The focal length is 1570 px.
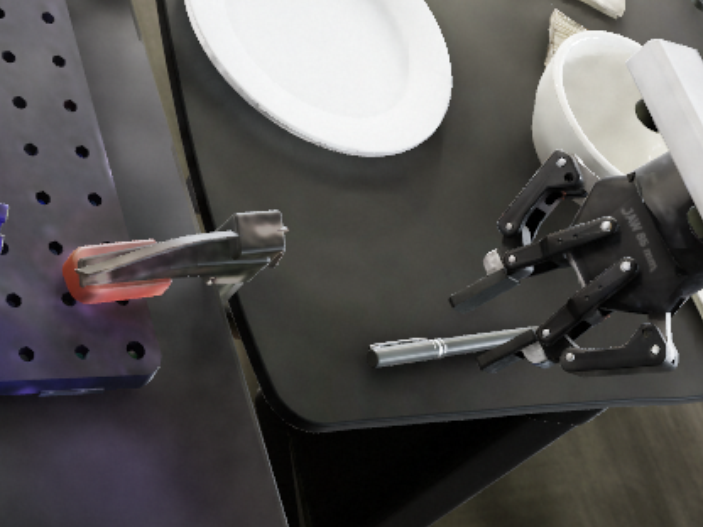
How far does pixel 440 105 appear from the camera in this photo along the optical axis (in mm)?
1002

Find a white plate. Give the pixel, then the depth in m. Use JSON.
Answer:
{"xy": [315, 66], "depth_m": 0.975}

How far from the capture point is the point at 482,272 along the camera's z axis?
0.965 metres

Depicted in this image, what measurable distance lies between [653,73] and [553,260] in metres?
0.146

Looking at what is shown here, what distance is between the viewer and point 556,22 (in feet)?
3.675

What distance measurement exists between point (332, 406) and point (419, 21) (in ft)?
1.013

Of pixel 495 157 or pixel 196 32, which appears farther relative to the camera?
pixel 495 157

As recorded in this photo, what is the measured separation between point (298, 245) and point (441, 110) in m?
0.163

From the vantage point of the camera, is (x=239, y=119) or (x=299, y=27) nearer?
(x=239, y=119)

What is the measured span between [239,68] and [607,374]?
0.911 ft

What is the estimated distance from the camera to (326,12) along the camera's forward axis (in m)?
1.007

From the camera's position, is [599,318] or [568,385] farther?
[568,385]

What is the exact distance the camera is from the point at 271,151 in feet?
3.021

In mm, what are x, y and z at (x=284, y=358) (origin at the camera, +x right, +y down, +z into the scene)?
(-36, 51, 847)

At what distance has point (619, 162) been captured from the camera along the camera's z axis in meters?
1.078

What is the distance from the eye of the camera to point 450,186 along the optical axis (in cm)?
98.9

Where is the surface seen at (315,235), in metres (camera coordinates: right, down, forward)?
(-0.021, -0.016, 0.905)

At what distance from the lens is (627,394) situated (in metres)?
0.979
